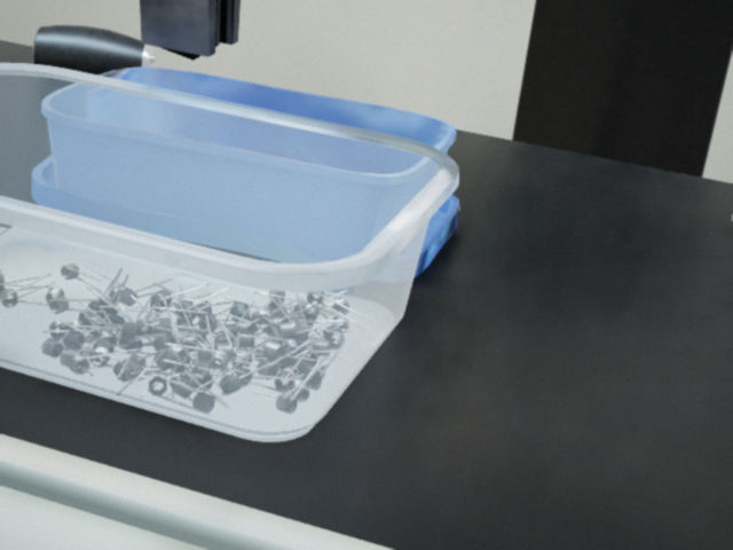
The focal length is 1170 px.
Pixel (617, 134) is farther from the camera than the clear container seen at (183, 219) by 0.684 m.
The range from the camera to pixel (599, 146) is 1.032 m.
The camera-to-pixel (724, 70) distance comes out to 1.059 m.
